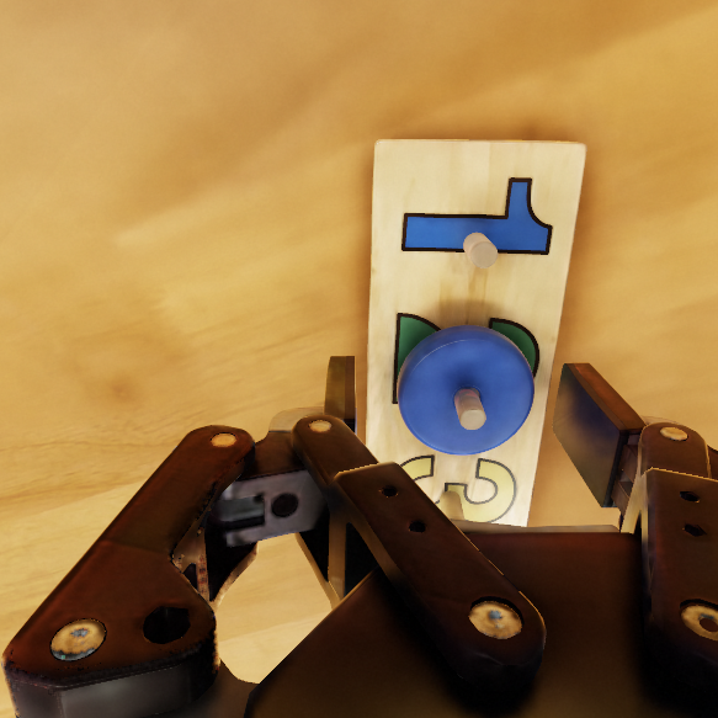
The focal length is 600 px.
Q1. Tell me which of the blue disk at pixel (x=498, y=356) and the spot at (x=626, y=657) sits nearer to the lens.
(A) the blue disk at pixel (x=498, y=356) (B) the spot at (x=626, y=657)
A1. B

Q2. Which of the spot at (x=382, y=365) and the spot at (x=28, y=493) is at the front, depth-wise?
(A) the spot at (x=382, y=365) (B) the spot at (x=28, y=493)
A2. A

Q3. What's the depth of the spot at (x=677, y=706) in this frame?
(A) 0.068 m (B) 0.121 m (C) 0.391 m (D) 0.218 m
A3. A

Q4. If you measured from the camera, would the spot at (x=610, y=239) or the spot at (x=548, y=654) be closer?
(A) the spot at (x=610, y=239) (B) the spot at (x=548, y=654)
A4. B

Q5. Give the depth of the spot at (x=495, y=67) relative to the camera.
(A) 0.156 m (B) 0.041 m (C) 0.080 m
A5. A

